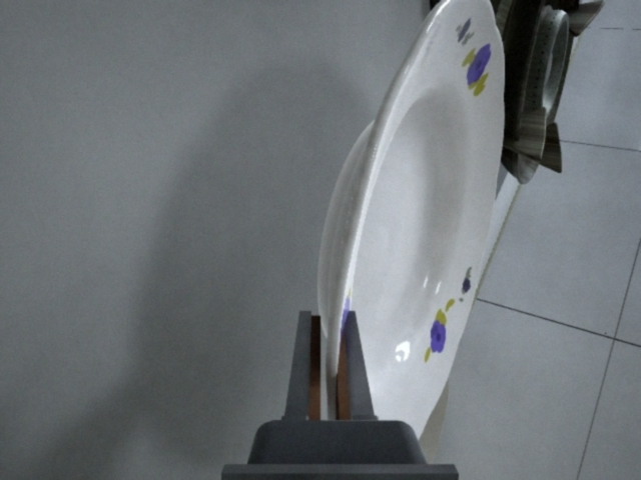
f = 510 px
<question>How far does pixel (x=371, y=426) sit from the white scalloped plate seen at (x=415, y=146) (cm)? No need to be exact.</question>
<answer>I get 18 cm.</answer>
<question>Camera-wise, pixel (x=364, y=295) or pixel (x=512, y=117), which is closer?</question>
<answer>Pixel (x=364, y=295), by the look of it.</answer>
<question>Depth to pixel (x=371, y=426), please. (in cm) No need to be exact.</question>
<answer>7 cm from the camera.</answer>
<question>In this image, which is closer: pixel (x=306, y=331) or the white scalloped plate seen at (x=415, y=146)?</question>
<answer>Pixel (x=306, y=331).</answer>
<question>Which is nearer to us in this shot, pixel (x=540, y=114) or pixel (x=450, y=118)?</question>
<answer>Pixel (x=450, y=118), by the look of it.</answer>
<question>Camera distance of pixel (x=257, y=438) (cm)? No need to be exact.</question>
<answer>Estimated at 7 cm.</answer>
